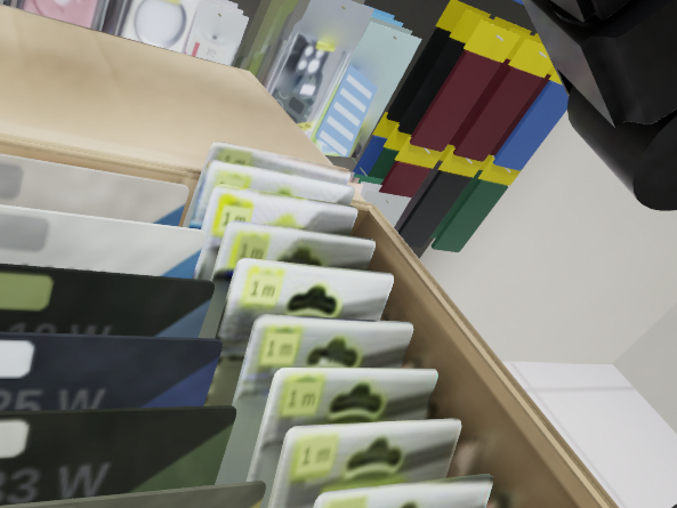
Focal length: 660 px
i need the depth for the small flat pack near 223,151
[centimeters] A rough figure will do. Just the number. Answer: 27
What's the additional depth of the surface at 291,285 compared with the surface at 325,432? [centimeters] A rough figure will do. Just the number. Answer: 5
how far away is the small flat pack near 223,151 from the surface at 50,90
[centimeters] A rough figure will do. Just the number. Answer: 8
Estimate the distance from the camera to the surface at 633,163. [centimeters] A rough figure will do. Just the number. Answer: 45
how far away is the surface at 472,438 from the camera in this shot
[centimeters] A rough figure will do. Just the number. Answer: 26
Find the distance between the surface at 87,369 and the camera. [centimeters] A rough figure will do. Just the number. Answer: 21
How far is the surface at 177,196 from where the picture was taken? [centimeters] A rough figure will do. Just the number. Answer: 27
